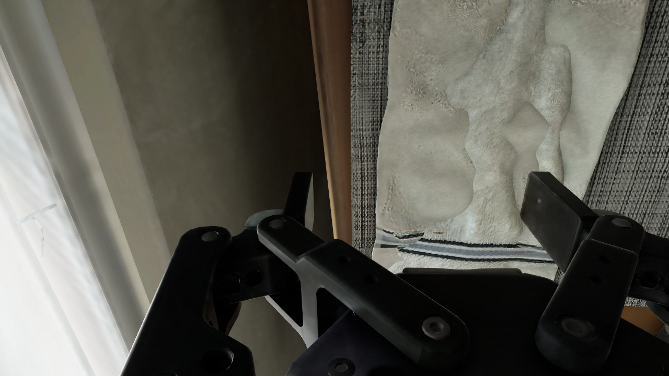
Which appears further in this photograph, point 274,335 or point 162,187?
point 274,335

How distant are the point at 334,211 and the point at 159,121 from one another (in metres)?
0.161

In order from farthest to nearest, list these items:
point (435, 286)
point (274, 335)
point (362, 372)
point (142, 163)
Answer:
point (274, 335), point (142, 163), point (435, 286), point (362, 372)

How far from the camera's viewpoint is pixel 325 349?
0.078 meters

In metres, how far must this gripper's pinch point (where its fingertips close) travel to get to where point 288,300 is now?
0.080

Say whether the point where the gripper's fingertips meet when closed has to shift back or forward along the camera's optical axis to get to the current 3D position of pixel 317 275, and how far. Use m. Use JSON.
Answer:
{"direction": "back", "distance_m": 0.079}

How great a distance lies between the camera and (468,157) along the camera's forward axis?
0.292 m

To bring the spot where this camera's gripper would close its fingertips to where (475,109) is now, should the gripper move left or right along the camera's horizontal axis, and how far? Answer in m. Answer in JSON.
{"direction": "right", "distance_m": 0.064}

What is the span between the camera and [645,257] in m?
0.110

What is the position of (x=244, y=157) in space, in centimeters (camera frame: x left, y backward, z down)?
(8.1, -35.6, -2.7)

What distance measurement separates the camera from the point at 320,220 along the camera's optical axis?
763mm

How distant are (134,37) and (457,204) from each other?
241 mm

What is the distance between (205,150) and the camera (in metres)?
0.279

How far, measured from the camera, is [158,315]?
0.083 m

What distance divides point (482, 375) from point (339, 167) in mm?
250

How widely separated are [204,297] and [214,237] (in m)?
0.024

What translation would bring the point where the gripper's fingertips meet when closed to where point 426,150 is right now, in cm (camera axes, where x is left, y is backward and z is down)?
(-3.4, -12.1, -2.4)

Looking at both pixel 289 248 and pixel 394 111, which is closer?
pixel 289 248

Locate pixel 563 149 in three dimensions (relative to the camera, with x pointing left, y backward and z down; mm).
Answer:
(-163, -282, -28)

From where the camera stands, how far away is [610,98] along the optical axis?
0.256 metres

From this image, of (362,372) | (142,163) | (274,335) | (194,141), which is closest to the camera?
(362,372)

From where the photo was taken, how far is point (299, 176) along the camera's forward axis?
150mm

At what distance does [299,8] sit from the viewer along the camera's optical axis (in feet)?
2.001

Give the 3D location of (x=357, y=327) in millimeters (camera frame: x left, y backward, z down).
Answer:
(-5, -83, 29)

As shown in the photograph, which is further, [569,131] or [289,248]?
[569,131]

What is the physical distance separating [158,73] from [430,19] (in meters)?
0.167

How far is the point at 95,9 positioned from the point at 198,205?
131mm
